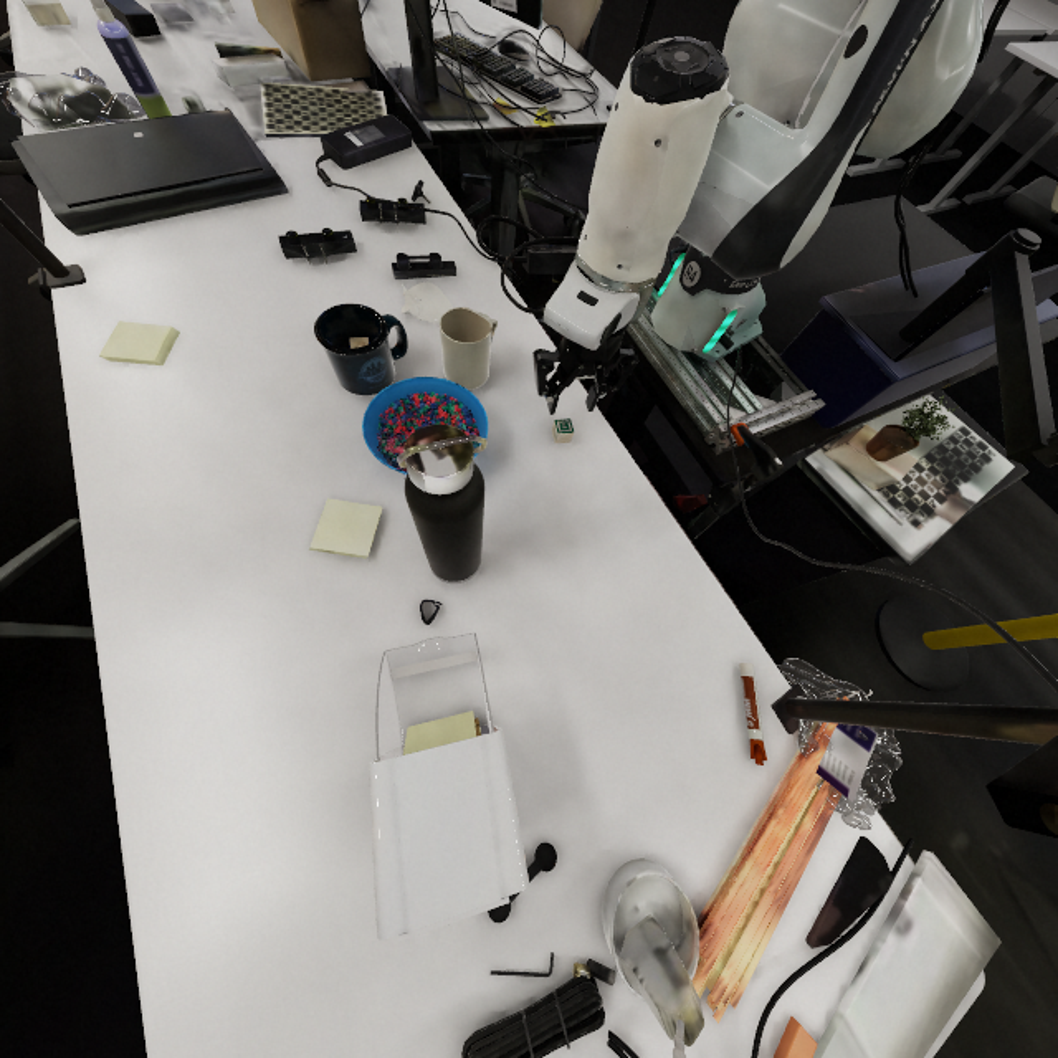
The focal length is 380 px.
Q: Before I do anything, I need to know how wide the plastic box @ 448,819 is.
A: 115 mm
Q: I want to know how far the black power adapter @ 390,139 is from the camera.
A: 899 mm
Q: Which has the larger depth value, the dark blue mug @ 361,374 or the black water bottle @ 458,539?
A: the dark blue mug
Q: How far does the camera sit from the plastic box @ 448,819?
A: 310 mm
